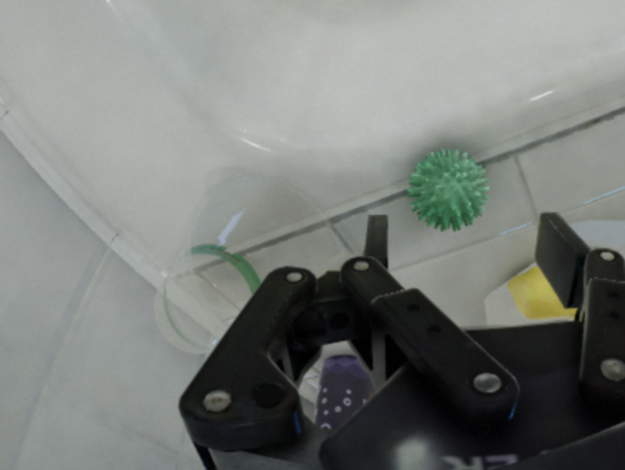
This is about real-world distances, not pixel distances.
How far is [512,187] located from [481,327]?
0.149 meters

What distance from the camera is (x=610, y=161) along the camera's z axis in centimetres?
19.6

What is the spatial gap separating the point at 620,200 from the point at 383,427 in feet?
0.749

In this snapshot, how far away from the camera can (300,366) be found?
0.118m

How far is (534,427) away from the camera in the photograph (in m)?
0.065

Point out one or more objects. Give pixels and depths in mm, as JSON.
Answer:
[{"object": "green spiky ball", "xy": [434, 187], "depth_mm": 193}]

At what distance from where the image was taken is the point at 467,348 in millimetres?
79

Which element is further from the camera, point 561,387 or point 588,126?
point 588,126

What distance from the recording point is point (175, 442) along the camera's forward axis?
0.271 meters

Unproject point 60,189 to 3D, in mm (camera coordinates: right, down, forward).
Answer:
(-167, -24, 255)

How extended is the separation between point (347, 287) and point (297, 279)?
14mm

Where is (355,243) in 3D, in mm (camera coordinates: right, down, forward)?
(26, 5, 264)

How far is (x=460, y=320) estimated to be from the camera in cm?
31.4

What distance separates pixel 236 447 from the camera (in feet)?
0.250

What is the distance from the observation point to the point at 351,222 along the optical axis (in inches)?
9.90

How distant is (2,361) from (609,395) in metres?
0.257

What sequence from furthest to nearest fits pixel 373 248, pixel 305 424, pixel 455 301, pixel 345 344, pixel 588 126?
pixel 345 344, pixel 455 301, pixel 588 126, pixel 373 248, pixel 305 424

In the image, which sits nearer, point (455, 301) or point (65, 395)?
point (65, 395)
